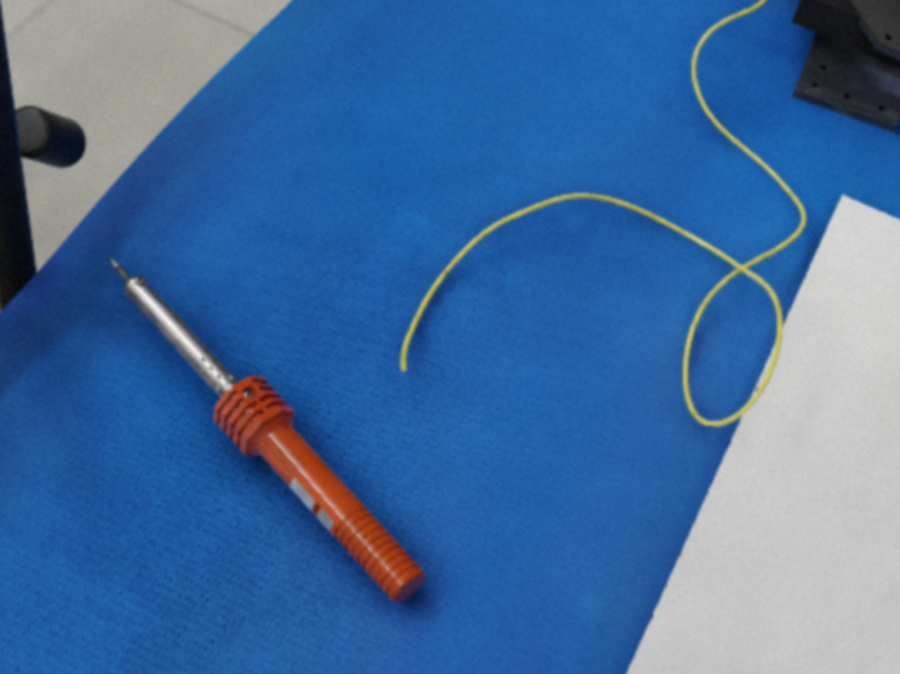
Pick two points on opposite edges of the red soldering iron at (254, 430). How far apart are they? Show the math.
Real span: about 2.6 cm
Opposite edges: (237, 446), (286, 402)
Apparent span = sqrt((286 - 237)^2 + (446 - 402)^2) = 66 px
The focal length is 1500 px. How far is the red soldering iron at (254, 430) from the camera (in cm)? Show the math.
Depth = focal length * real span / apparent span = 1500 * 2.6 / 66 = 59.1 cm
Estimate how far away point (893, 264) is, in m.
0.74
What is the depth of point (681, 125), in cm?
79.9
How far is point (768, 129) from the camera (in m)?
0.81
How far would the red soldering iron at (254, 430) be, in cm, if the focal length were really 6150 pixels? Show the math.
Depth = focal length * real span / apparent span = 6150 * 2.6 / 66 = 242.3 cm
